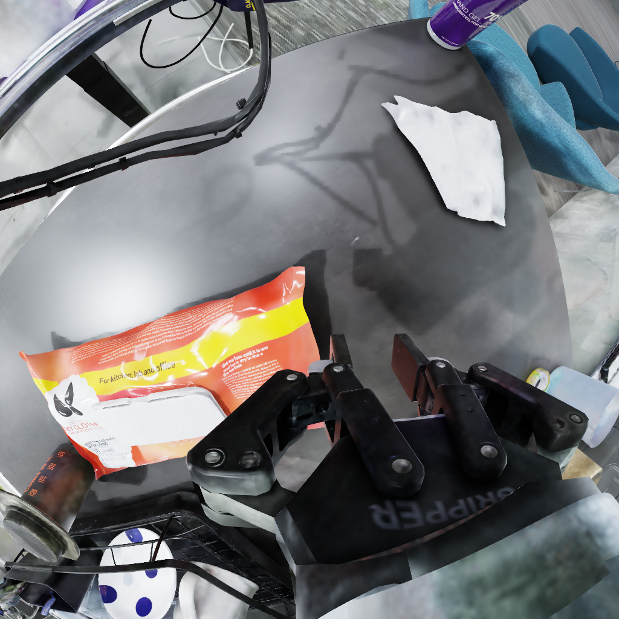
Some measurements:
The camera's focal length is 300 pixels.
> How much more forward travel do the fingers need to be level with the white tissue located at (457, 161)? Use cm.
Roughly 13.0 centimeters ahead of the tips.
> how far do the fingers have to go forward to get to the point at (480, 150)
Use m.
0.140 meters.
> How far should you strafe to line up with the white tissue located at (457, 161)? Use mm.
Probably 114 millimeters right.
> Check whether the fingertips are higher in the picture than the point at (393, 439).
Yes.
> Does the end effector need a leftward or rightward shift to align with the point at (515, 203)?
Pretty sure it's right.
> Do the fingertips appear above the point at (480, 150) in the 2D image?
No.
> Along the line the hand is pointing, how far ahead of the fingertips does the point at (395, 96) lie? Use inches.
5.0 inches or so.
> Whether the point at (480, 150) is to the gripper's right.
Yes
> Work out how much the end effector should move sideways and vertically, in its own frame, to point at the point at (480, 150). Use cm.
It's 14.9 centimeters right and 15.1 centimeters up.
